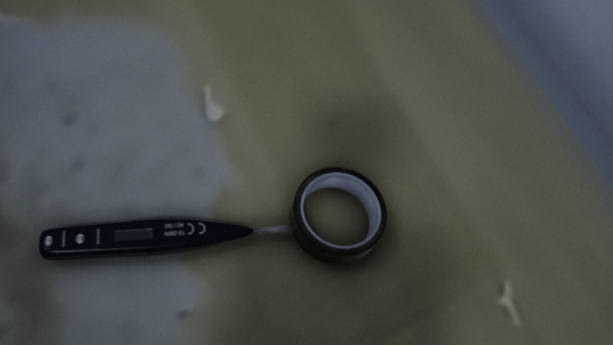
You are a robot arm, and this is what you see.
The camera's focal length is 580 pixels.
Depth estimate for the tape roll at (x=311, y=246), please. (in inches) around 11.8 inches
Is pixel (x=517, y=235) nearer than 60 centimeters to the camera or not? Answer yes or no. yes
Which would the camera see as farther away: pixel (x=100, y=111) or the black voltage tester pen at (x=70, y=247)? pixel (x=100, y=111)
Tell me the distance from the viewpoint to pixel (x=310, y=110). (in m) around 0.352 meters
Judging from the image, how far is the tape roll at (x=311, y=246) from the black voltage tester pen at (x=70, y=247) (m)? around 0.120 meters
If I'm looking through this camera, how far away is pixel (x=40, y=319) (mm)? around 271 millimeters
